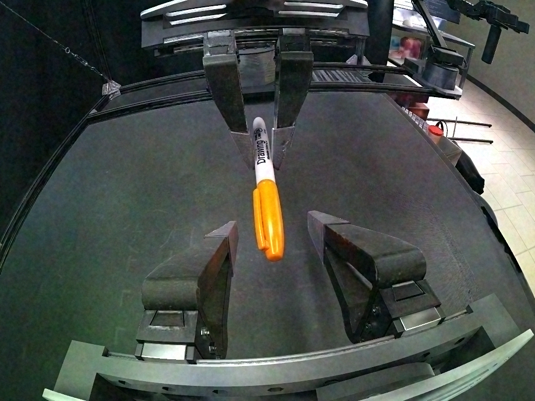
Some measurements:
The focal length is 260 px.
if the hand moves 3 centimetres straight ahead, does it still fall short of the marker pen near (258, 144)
Yes.
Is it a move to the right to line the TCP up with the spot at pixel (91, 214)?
No.
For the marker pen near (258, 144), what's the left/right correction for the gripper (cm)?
Left 0.6 centimetres.
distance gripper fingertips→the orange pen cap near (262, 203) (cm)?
Approximately 1.5 centimetres.
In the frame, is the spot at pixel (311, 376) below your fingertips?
Yes.
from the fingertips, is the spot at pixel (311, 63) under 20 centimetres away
Yes.
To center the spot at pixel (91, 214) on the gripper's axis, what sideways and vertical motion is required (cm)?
Left 24.5 centimetres, then down 8.7 centimetres.
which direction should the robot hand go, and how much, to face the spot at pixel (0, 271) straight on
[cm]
Left 41.3 centimetres, then down 12.4 centimetres.
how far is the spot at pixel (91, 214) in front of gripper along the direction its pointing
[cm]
Approximately 15.3 centimetres.
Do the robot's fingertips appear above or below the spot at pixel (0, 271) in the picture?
Above.
